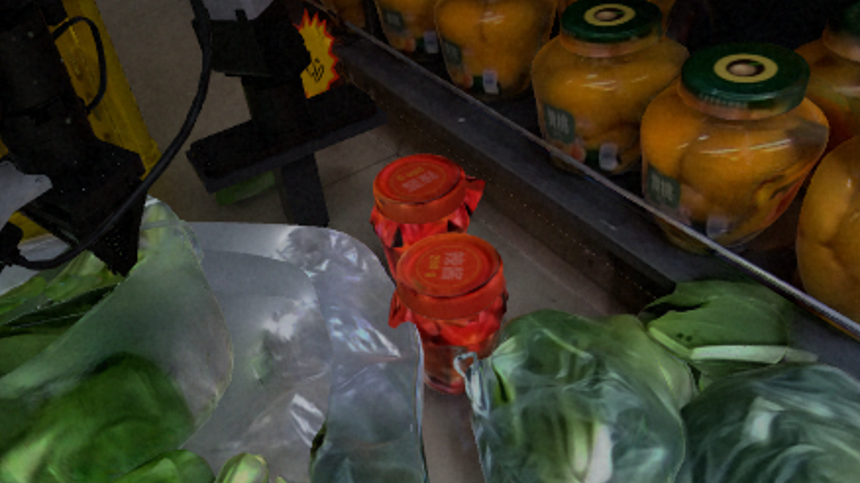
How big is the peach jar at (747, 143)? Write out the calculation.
Physical span ≈ 12.6 cm
Edges: (664, 90), (804, 179)
Span in pixels = √((804 − 664)² + (179 − 90)²) = 166 px
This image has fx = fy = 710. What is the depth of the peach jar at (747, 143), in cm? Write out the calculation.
Distance from the camera = focal length × physical span ÷ span in pixels = 710 × 12.6 ÷ 166 = 53.9 cm
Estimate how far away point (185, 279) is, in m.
0.592
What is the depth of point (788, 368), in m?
0.474
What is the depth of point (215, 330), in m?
0.626
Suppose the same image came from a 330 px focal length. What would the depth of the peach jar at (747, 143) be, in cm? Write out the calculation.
Distance from the camera = focal length × physical span ÷ span in pixels = 330 × 12.6 ÷ 166 = 25.0 cm
